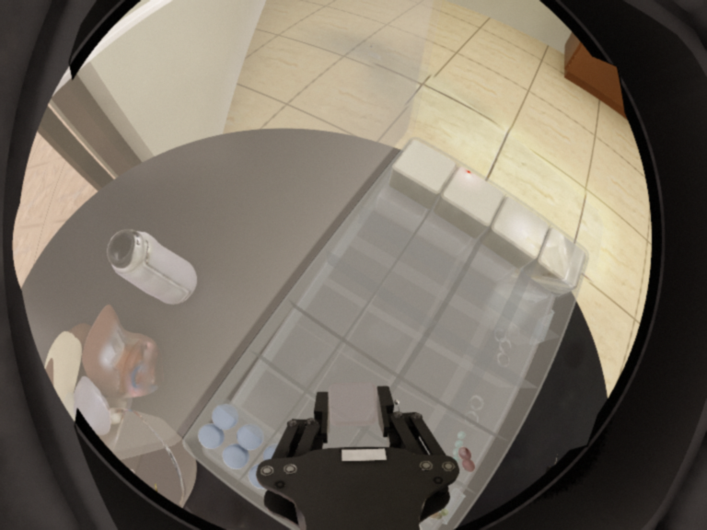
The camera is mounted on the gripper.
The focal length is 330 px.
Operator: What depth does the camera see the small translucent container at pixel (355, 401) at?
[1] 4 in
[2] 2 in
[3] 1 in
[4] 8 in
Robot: [4] 8 in
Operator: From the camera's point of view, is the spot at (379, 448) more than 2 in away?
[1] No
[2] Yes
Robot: [2] Yes
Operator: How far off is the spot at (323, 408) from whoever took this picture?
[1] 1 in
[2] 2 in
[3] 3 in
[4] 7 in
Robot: [4] 7 in
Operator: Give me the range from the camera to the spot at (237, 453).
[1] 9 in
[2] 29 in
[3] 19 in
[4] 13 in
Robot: [1] 9 in
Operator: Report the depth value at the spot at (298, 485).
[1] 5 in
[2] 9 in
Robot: [1] 5 in
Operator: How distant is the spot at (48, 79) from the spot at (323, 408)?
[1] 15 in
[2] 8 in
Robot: [2] 8 in
